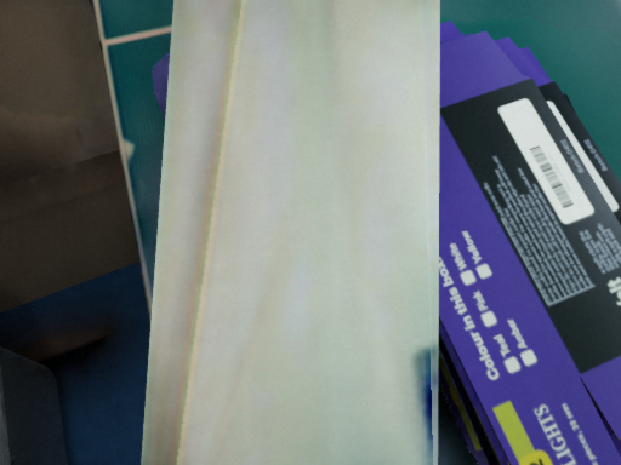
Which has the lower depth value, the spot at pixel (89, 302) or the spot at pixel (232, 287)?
the spot at pixel (232, 287)
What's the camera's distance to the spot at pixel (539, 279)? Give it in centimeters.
~20.4 cm
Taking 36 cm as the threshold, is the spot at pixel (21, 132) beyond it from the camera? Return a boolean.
true
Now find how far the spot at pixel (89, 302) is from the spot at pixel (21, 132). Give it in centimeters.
~55.4 cm
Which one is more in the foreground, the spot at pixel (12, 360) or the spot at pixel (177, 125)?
the spot at pixel (177, 125)
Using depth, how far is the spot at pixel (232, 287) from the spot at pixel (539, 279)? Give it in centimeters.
~11.8 cm
